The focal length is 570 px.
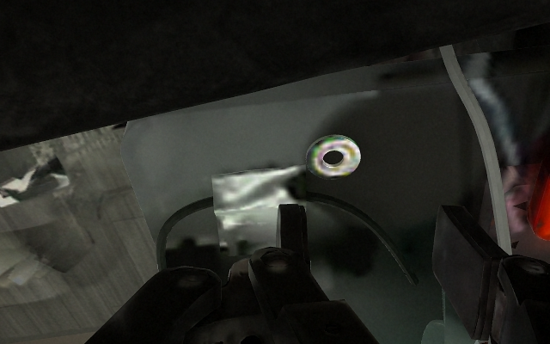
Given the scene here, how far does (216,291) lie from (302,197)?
13.2cm

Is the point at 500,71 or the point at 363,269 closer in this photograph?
the point at 500,71

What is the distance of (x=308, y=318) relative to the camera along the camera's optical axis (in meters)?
0.093

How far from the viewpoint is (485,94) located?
0.220 m

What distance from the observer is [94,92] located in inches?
6.55

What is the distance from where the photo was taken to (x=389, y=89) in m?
0.218

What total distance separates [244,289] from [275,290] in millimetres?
20

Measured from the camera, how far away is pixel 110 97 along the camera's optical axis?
168mm

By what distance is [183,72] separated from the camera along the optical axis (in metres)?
0.163

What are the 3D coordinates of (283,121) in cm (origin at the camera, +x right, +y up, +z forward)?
(0.3, 2.0, 22.6)

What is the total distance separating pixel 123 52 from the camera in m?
0.158

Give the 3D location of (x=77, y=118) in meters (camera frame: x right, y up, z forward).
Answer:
(-0.059, 0.016, 0.172)

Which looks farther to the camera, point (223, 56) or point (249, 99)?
point (249, 99)

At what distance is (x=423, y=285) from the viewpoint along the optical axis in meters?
0.297

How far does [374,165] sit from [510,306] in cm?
13.2

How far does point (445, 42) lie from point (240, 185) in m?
0.113

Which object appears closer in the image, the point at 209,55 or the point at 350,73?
the point at 209,55
